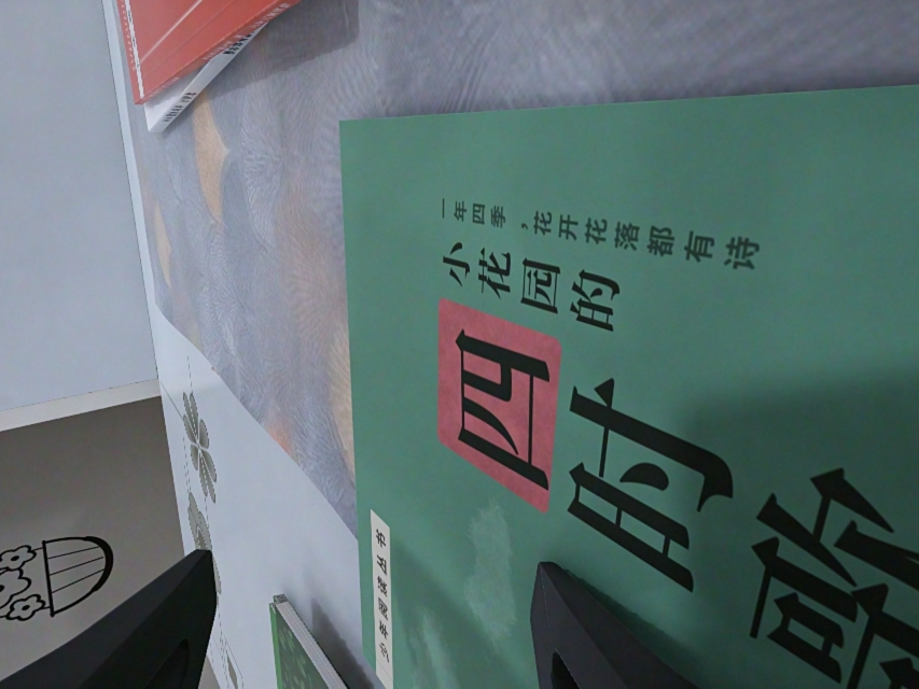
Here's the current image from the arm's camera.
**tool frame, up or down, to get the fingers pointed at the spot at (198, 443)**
Move down.

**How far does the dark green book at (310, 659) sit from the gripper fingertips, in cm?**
The gap is 14.1 centimetres.

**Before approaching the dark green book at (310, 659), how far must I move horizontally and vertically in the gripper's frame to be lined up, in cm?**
Go 2.9 centimetres left and 11.5 centimetres down.

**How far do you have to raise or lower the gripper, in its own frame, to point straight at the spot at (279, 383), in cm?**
You'd move 2.6 centimetres down.

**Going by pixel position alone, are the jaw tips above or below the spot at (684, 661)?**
The jaw tips appear above the spot at (684, 661) in the picture.

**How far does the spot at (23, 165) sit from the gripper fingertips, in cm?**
The gap is 44.9 centimetres.

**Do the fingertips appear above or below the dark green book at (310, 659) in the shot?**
The fingertips appear above the dark green book at (310, 659) in the shot.

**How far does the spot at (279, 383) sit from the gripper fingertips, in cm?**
The gap is 14.3 centimetres.

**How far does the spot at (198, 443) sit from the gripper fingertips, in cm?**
The gap is 35.0 centimetres.

